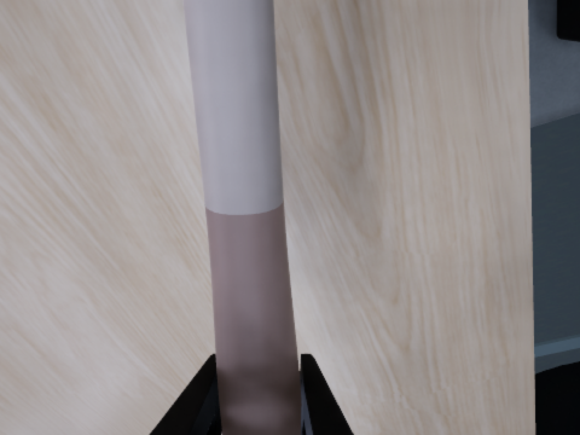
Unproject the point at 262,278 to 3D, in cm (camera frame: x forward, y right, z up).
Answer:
(7.0, -0.6, -1.2)

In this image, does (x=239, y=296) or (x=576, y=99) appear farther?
(x=576, y=99)

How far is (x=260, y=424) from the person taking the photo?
90mm

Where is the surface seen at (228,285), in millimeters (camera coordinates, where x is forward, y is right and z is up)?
(71, -12, -13)

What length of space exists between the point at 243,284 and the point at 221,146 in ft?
0.09

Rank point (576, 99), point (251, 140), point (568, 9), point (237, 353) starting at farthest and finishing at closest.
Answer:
point (576, 99)
point (568, 9)
point (237, 353)
point (251, 140)

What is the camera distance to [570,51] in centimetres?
62.3

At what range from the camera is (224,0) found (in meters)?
0.05

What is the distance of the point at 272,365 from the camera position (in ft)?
0.27

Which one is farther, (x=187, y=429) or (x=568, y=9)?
(x=568, y=9)

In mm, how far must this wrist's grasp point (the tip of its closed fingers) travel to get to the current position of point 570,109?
815

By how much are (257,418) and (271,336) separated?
1.08 inches

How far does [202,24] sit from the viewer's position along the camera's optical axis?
5.0 centimetres

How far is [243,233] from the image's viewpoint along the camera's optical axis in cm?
6.5

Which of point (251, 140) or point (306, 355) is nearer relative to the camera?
point (251, 140)

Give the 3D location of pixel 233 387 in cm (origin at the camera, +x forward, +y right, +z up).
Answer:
(8.5, -1.4, -4.0)

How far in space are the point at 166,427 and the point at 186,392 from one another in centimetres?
1.2

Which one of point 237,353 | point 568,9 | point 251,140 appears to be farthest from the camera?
point 568,9

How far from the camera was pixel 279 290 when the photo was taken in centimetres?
7.3

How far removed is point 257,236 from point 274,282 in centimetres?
1.2

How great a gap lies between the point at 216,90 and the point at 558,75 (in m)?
0.80

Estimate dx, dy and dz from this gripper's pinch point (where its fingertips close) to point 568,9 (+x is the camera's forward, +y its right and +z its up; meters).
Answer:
(0.460, 0.435, 0.364)

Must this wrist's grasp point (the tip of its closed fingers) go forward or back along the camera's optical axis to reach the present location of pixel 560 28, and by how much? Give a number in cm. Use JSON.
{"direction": "forward", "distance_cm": 49.1}

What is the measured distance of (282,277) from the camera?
0.07 metres

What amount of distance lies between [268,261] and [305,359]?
0.132 ft

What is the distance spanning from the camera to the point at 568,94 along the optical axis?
660mm
